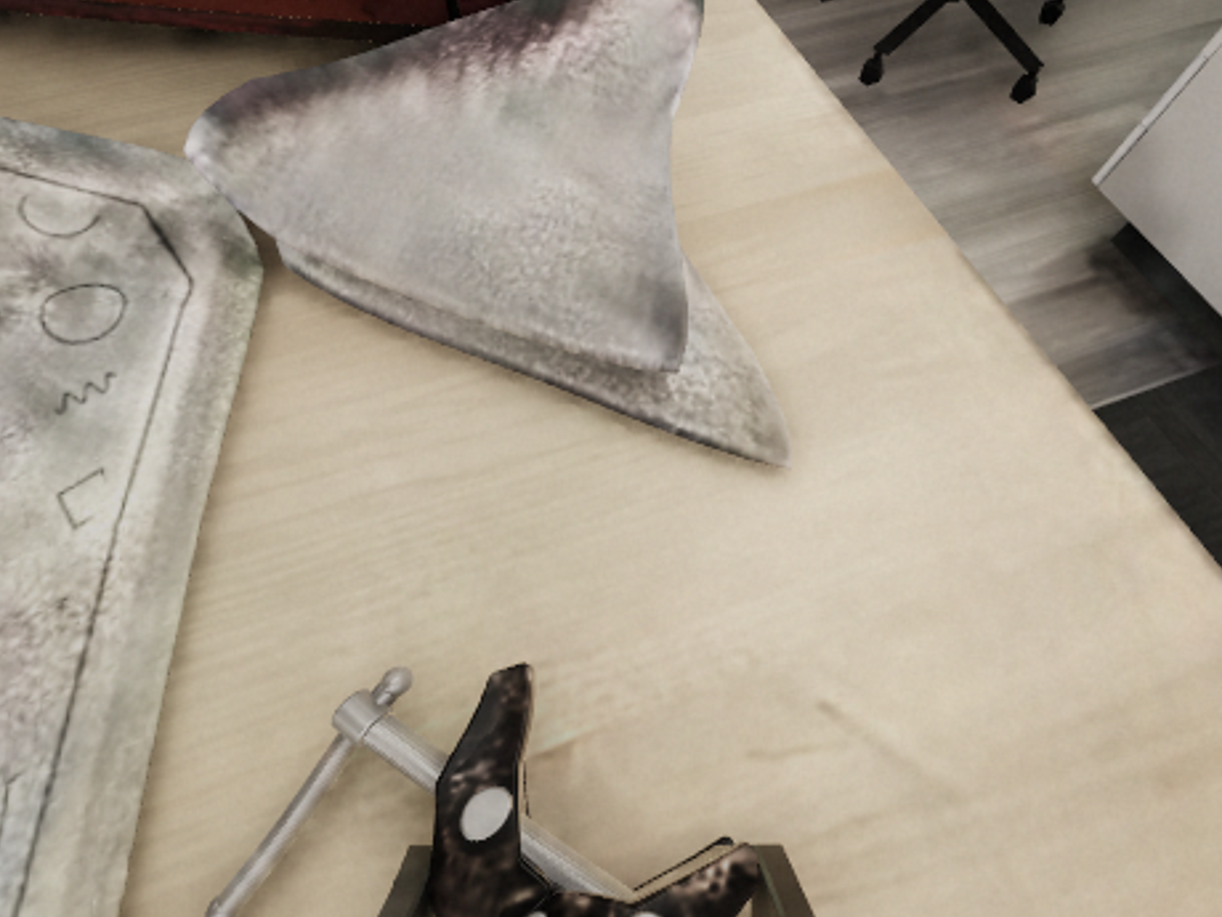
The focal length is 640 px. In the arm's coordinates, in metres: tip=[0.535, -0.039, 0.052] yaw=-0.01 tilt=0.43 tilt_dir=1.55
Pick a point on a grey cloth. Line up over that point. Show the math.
Grey cloth: pixel (556, 131)
Going straight down, the gripper lands at: (596, 862)
Gap right in the image ≈ -0.015 m
Gap up in the image ≈ 0.225 m
Image right, in the arm's axes = (cos(yaw), sin(yaw)) = (cos(-0.01), sin(-0.01)) = (1.000, -0.010)
Image up, in the arm's axes = (-sin(yaw), cos(yaw)) = (0.010, 1.000)
Move = gap right * image right + gap up * image up = -0.015 * (1.000, -0.010) + 0.225 * (0.010, 1.000) = (-0.013, 0.225) m
New position = tip + move = (0.535, -0.039) + (-0.013, 0.225) = (0.522, 0.186) m
Distance to move = sqrt((-0.013)^2 + 0.225^2) = 0.225 m
Already lined up (within 0.02 m)? 0.225 >= 0.02, so no
